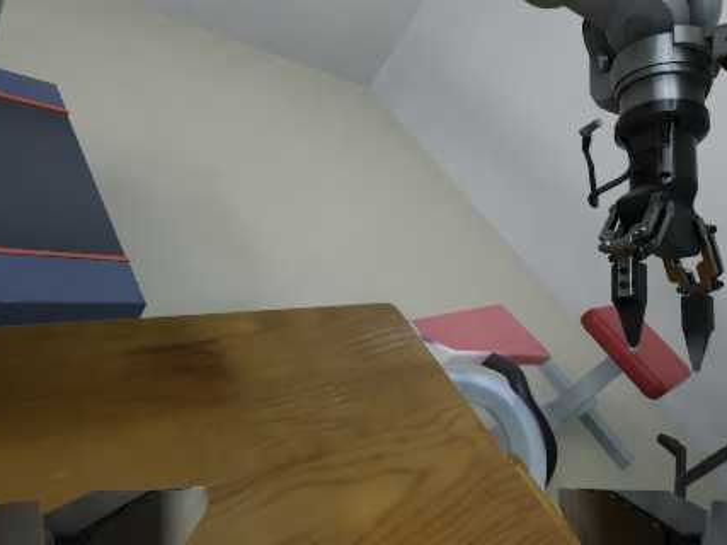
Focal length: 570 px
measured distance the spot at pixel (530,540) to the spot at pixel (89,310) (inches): 34.9
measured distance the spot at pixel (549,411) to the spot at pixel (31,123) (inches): 66.3
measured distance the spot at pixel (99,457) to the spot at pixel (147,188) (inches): 61.4
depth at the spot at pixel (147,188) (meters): 1.723
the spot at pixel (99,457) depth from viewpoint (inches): 11.4
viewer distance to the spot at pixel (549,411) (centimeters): 187.7
